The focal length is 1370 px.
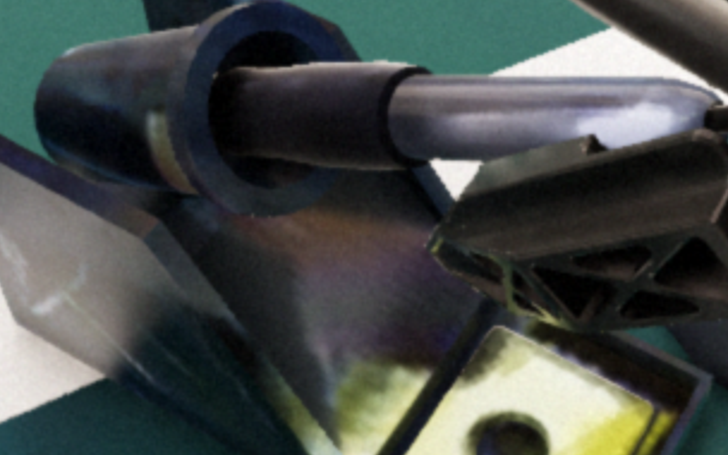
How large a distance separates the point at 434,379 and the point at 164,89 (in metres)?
0.12

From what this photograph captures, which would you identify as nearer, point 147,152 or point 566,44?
point 147,152

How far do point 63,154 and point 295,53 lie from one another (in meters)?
0.07

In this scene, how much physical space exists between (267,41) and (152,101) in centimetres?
2.7

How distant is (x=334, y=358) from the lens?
34.1 centimetres

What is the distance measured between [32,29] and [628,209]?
1.064ft

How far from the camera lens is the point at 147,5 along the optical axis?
36.5cm

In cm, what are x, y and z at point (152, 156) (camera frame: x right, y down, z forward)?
(-4.5, -1.5, 30.2)

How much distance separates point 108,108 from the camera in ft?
1.01

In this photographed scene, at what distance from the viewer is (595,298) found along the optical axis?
0.622 ft

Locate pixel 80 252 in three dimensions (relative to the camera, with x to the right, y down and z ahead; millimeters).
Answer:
(-64, 5, 324)

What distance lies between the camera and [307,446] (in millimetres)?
332

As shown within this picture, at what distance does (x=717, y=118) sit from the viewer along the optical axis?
0.21 meters

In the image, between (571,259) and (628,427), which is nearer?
(571,259)

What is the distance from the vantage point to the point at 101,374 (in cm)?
38.1

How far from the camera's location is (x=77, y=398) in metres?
0.38
